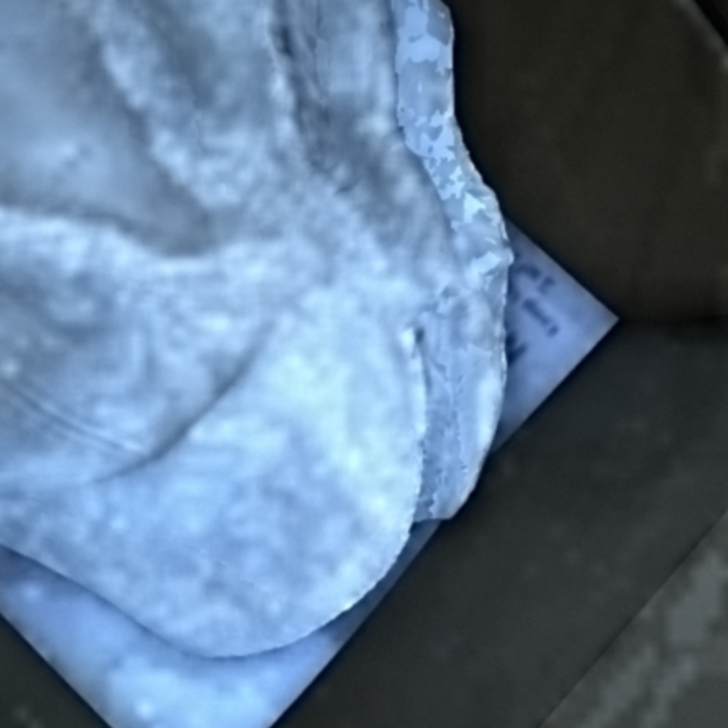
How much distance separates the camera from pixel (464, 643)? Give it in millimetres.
119 millimetres
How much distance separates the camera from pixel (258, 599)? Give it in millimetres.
144 millimetres
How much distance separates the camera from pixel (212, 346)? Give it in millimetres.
128 millimetres
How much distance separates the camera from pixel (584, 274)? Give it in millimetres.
175 millimetres
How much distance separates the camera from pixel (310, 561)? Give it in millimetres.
140 millimetres
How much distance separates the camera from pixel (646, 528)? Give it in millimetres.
104 millimetres
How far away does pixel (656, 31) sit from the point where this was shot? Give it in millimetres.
103 millimetres
